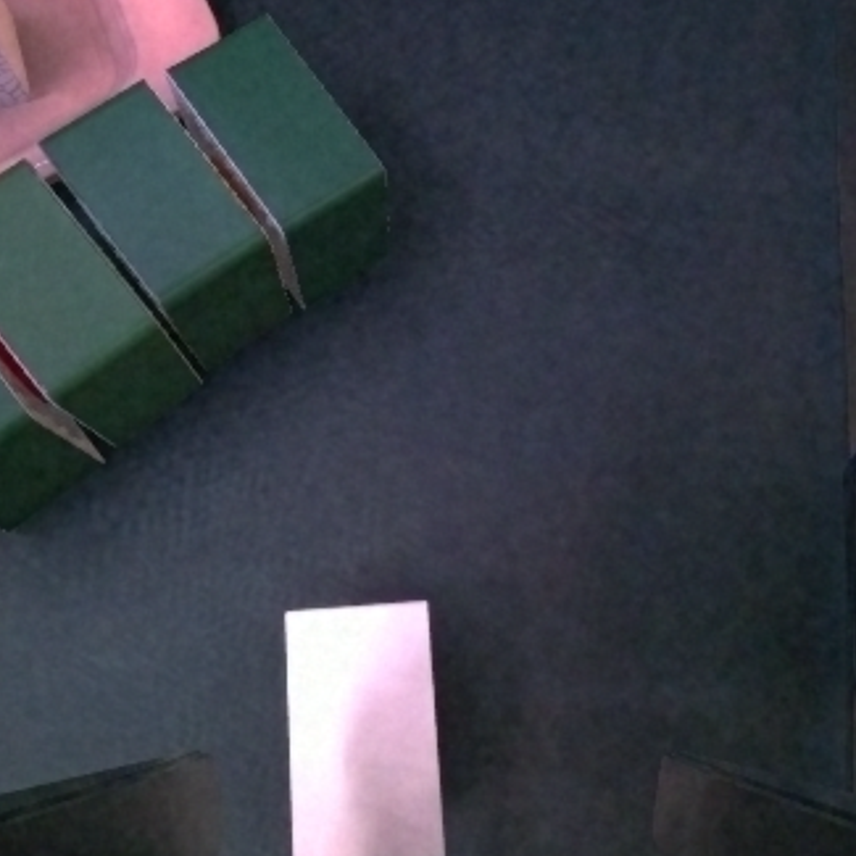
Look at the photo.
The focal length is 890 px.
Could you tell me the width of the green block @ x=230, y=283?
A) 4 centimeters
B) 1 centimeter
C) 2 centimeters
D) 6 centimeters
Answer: C
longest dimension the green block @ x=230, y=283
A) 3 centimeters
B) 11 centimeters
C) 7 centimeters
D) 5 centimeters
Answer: D
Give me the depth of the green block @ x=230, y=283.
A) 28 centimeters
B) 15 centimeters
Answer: B
